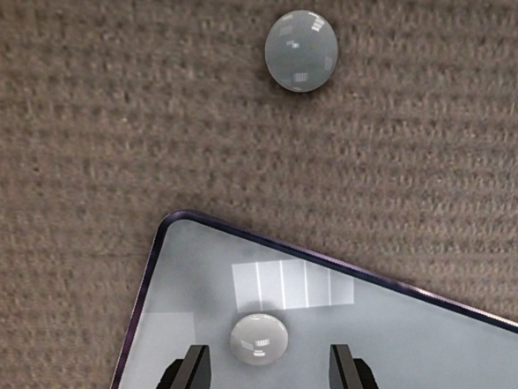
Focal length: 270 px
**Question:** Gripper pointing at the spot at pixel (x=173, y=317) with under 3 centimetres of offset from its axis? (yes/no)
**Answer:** No.

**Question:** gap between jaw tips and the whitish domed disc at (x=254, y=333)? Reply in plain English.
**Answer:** Roughly 2 centimetres.

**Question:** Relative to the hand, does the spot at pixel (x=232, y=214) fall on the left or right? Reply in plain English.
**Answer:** That's left.

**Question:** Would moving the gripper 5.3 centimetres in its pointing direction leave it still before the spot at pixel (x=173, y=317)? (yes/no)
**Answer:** No.

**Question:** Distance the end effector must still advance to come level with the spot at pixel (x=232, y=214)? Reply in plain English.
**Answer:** That'd be 3 centimetres.

